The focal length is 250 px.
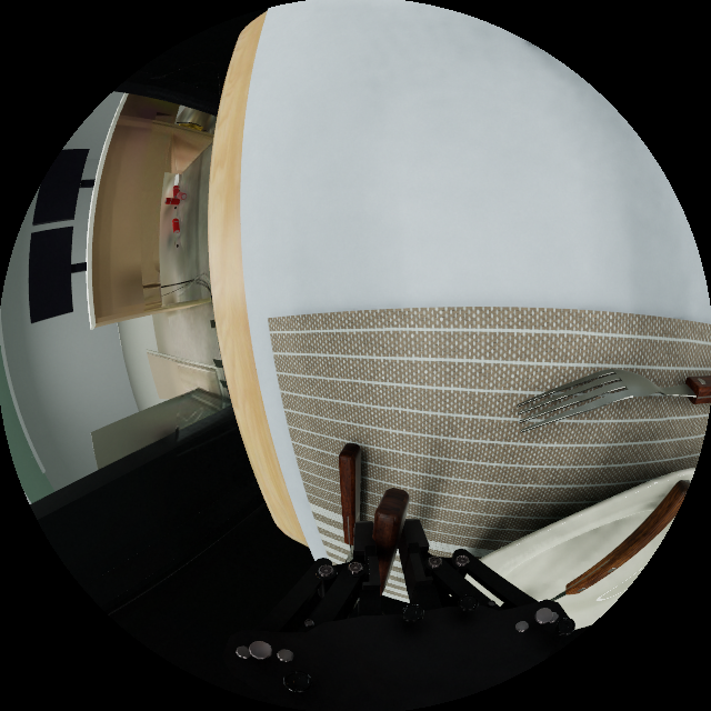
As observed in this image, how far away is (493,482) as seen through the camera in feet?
0.335

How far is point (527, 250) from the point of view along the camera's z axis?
7.6 centimetres

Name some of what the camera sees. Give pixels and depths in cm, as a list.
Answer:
- wooden handled utensil [349,467]: 12.6 cm

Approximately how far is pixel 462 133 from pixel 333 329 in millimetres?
117

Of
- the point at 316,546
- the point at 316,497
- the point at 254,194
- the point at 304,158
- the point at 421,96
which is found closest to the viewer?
the point at 421,96

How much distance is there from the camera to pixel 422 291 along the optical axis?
10.2 centimetres

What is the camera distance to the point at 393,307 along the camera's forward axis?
0.110 m

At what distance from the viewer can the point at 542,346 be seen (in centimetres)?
8.0

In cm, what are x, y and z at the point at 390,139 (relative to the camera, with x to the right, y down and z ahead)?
(1.7, -10.4, 8.6)

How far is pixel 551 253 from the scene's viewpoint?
2.79 inches

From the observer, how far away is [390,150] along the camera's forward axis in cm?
8.8

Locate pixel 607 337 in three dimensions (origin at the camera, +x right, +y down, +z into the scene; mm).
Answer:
(103, -7, 63)

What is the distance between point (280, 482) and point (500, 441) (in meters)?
0.224

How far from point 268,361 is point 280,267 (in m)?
0.063

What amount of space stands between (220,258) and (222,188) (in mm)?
71

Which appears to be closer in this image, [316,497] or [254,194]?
[254,194]

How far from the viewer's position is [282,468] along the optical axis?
0.189m

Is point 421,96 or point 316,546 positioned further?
point 316,546
